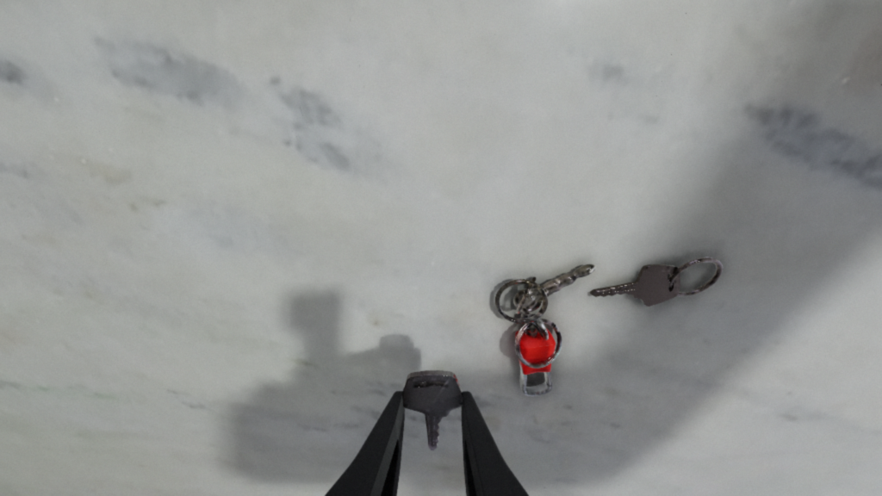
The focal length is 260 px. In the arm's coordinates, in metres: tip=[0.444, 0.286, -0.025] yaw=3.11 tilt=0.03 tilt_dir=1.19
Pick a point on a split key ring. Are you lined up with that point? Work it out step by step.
Split key ring: pixel (663, 290)
Spot straight below the gripper: (436, 314)
Gap right in the image ~ 0.125 m
Gap up in the image ~ 0.021 m
Image right, in the arm's axes = (cos(yaw), sin(yaw)) = (cos(3.11), sin(3.11)) = (-1.000, 0.032)
Image up, in the arm's axes = (-sin(yaw), cos(yaw)) = (-0.032, -1.000)
Move = gap right * image right + gap up * image up = 0.125 * (-1.000, 0.032) + 0.021 * (-0.032, -1.000) = (-0.126, -0.017) m
New position = tip + move = (0.444, 0.286) + (-0.126, -0.017) = (0.318, 0.269) m
Length of the move = sqrt((-0.126)**2 + (-0.017)**2) = 0.127 m
Lined up (within 0.02 m)? 0.127 >= 0.02, so no
